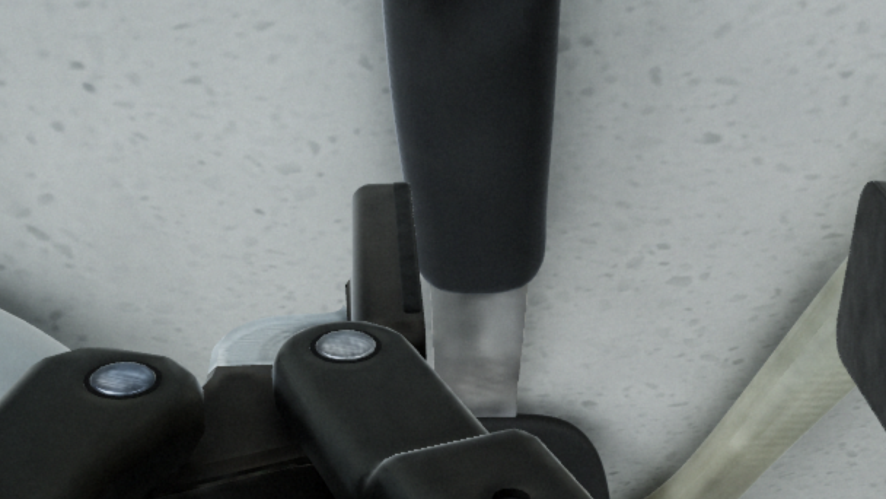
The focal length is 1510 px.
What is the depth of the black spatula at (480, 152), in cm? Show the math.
Physical span: about 2.6 cm
Edge pixels: (399, 158), (550, 147)
Span in pixels = sqrt((550 - 399)^2 + (158 - 147)^2) = 151 px
Depth = focal length * physical span / span in pixels = 1510 * 2.6 / 151 = 26.0 cm
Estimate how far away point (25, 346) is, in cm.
29.2
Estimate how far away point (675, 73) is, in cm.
26.4
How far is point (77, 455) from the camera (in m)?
0.10
